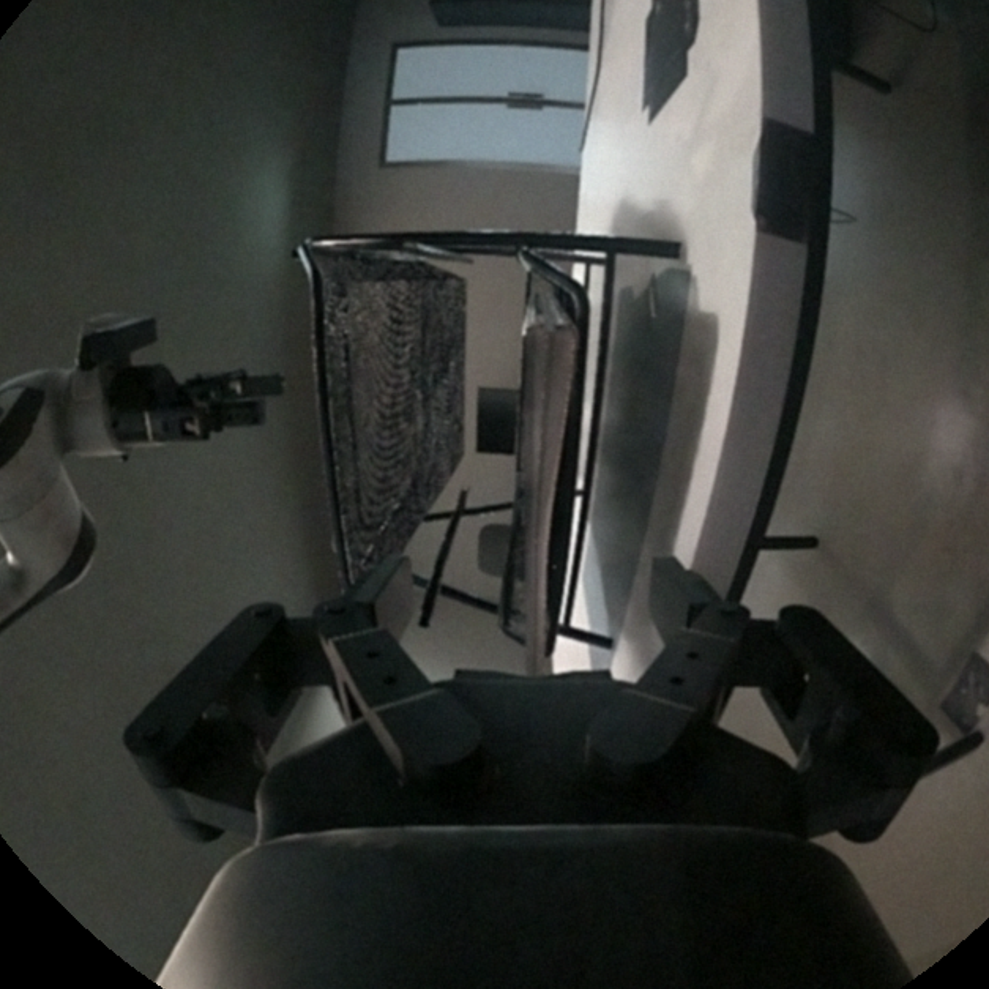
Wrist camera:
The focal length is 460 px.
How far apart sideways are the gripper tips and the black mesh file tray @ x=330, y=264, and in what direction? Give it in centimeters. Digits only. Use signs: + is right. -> -11.4
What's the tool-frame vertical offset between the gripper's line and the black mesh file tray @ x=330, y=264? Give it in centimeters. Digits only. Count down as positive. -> -13.5
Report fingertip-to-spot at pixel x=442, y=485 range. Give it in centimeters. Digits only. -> 34.6
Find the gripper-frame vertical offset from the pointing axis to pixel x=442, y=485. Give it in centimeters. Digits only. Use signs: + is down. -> 4.4
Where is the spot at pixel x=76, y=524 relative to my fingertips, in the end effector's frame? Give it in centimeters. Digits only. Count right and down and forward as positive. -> -41.0, 4.4, 10.9
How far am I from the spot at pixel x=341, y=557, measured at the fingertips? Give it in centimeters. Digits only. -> 14.4
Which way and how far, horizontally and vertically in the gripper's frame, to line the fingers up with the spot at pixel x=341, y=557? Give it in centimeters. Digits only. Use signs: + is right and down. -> -10.8, 3.2
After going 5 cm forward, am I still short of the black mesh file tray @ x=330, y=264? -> Yes.
